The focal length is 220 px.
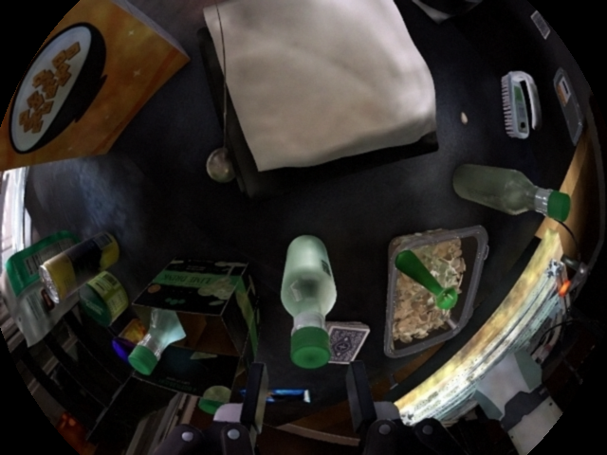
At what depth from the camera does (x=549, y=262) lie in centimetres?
24.0

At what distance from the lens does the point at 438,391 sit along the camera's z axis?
327mm

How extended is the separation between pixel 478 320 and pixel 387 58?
0.507 m

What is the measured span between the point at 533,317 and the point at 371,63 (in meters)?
0.523

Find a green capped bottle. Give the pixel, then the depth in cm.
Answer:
(303, 276), 17.1 cm

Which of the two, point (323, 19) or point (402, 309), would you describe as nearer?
point (323, 19)

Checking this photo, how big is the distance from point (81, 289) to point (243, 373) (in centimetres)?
31.4

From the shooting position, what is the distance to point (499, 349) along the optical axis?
0.265 metres

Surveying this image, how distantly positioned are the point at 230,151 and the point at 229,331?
17.3 cm

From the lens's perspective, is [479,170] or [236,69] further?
[479,170]

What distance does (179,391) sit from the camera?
13.6 centimetres

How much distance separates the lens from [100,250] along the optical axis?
0.227m

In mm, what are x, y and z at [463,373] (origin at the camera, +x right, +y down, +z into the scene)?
(340, 311, 306)

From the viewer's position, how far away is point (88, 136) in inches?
6.51

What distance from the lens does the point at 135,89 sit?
6.78 inches

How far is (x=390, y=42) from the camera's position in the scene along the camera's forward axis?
0.128m

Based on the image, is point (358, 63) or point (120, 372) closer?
point (358, 63)

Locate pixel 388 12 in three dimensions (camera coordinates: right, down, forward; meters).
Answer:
(0.073, -0.186, 0.115)
